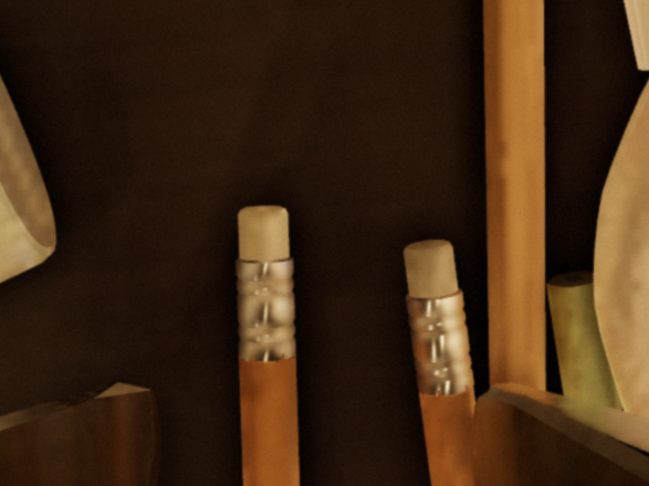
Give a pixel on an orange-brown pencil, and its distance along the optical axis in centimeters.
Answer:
[526,315], 11.4 centimeters

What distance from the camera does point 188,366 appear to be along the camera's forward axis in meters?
0.123

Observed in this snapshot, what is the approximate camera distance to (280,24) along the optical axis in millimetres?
113

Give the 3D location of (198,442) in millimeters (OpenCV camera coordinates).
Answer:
(-18, 28, 125)

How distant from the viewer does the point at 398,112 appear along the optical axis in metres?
0.116

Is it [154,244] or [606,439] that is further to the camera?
[154,244]

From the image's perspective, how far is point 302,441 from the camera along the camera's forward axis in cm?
12.5

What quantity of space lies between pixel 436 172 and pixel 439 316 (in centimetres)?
1.9

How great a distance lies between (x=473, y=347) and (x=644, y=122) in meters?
0.038

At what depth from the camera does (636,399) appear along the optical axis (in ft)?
0.358

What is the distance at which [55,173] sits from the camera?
0.116 m

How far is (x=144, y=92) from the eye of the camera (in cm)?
11.4

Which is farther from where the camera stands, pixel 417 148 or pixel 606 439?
pixel 417 148

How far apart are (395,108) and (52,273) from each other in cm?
5.1

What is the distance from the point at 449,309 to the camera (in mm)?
113

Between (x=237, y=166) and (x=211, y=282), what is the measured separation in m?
0.016

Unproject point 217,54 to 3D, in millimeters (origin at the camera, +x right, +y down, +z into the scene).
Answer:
(-14, -24, 114)
